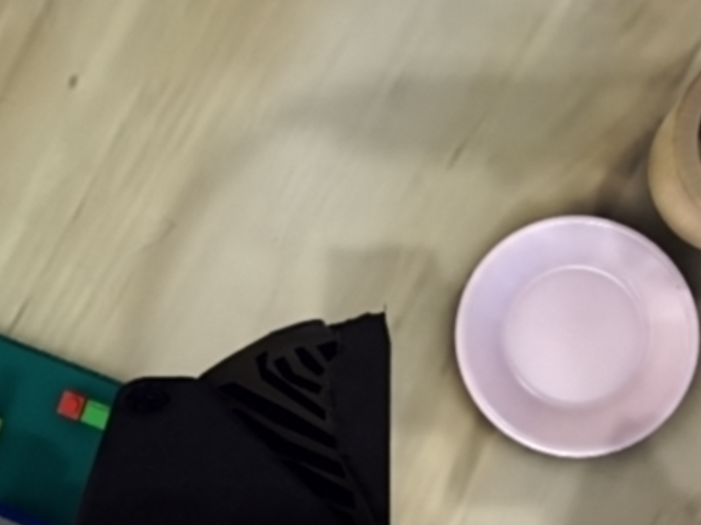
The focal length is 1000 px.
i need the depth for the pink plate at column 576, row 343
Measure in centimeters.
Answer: about 32.9 centimeters
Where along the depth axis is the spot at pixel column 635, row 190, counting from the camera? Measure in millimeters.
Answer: about 333 millimeters
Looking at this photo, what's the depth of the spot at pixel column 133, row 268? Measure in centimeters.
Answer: about 36.1 centimeters
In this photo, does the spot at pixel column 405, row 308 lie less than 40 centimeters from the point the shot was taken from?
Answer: yes
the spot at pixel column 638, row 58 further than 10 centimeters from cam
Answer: yes
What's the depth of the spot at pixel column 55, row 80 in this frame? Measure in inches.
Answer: about 14.6 inches
